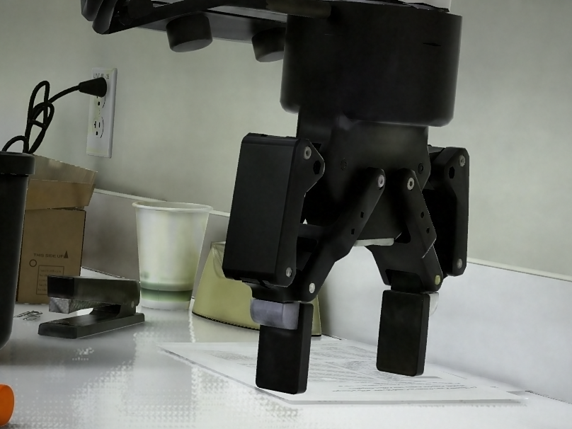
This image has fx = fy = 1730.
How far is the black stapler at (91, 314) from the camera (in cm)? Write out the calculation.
Real size ≈ 5.5 cm
Endpoints: (90, 335), (93, 276)
Apparent size = √((93 - 90)² + (335 - 276)²) = 59 px
Depth = focal length · real size / apparent size = 1730 · 5.5 / 59 = 161.3 cm
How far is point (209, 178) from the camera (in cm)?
201.4
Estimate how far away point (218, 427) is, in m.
1.181
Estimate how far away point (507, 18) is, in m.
1.548
